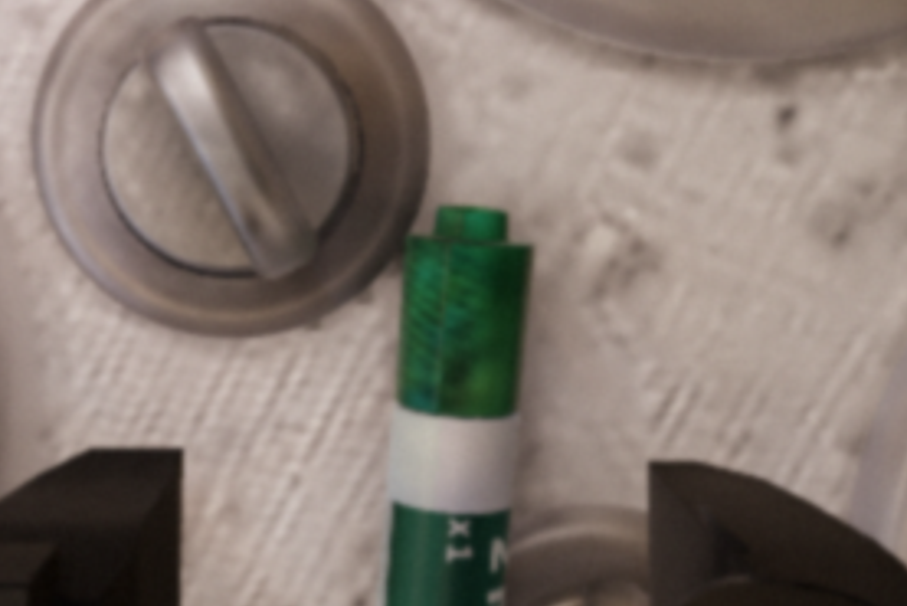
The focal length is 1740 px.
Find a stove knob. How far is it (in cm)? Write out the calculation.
Position in the image: (250, 139)
Edge pixels: (114, 86), (343, 201)
Size in the image = sqrt((343 - 114)^2 + (201 - 86)^2) = 256 px
Actual size ≈ 3.3 cm
Distance from the camera = focal length * actual size / size in the image = 1740 * 3.3 / 256 = 22.4 cm
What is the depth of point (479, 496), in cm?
23.1
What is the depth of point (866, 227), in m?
0.249
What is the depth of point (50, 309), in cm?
24.2
